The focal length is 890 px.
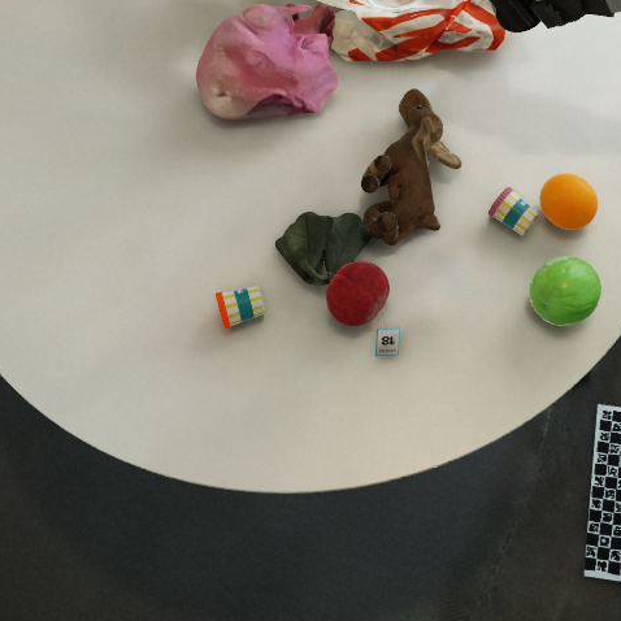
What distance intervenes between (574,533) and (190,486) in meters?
0.734

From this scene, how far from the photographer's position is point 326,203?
1131 millimetres

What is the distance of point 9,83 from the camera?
1.251m

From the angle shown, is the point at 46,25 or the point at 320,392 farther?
the point at 46,25

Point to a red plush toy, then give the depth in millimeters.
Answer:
(356, 281), 1006 millimeters

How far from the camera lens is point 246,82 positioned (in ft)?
3.650

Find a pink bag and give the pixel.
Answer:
(261,50)

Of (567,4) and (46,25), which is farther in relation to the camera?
(46,25)

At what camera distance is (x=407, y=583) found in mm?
1699

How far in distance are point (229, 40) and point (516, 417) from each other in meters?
0.582

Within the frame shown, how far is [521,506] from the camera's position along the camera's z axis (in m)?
1.721

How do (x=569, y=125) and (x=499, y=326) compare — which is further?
(x=569, y=125)

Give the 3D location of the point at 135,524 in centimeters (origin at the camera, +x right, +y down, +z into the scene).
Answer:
(-32.2, 39.2, 179.5)

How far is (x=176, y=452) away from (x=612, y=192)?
612mm

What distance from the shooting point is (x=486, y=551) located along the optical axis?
5.582 feet

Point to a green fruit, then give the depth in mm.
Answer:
(563, 292), 974 mm

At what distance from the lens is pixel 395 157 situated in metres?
1.072

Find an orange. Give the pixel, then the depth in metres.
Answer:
(557, 202), 1.028 metres

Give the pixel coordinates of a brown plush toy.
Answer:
(428, 131)

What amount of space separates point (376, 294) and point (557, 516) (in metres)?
0.896

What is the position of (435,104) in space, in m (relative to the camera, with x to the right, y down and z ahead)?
(0.169, -0.278, 1.168)

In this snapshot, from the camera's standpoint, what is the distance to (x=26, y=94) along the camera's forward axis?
1.242 m
